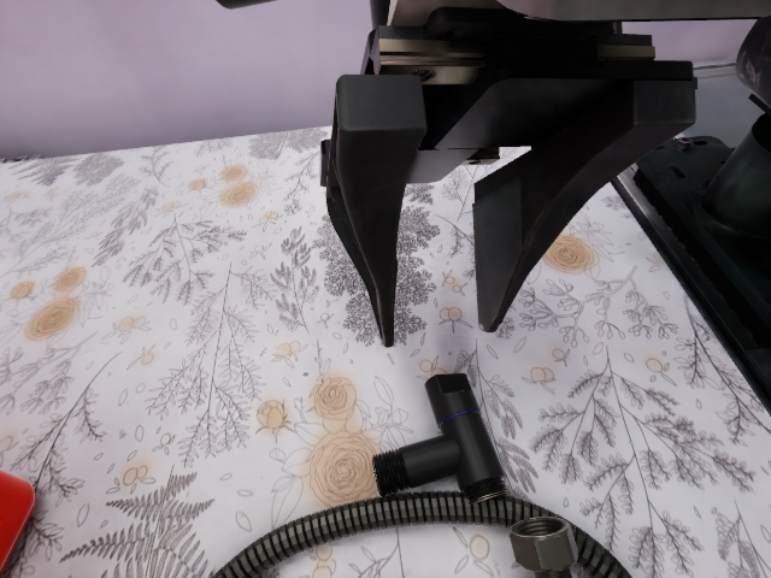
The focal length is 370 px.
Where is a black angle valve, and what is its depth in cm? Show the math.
Pixel: (457, 406)
Opposite edges: (372, 462), (487, 430)
Size in pixels = sqrt((487 - 372)^2 + (462 - 430)^2) = 119 px
Actual size ≈ 6.2 cm
Depth = focal length * actual size / size in pixels = 370 * 6.2 / 119 = 19.3 cm
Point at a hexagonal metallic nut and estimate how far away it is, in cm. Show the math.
Pixel: (552, 552)
Opposite edges: (514, 556), (574, 539)
Size in pixels = sqrt((574 - 514)^2 + (556 - 539)^2) = 62 px
Actual size ≈ 2.5 cm
Depth = focal length * actual size / size in pixels = 370 * 2.5 / 62 = 14.9 cm
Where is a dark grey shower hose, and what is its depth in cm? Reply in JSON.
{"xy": [360, 517], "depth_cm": 17.8}
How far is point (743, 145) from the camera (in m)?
0.232
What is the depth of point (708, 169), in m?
0.296
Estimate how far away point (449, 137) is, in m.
0.128
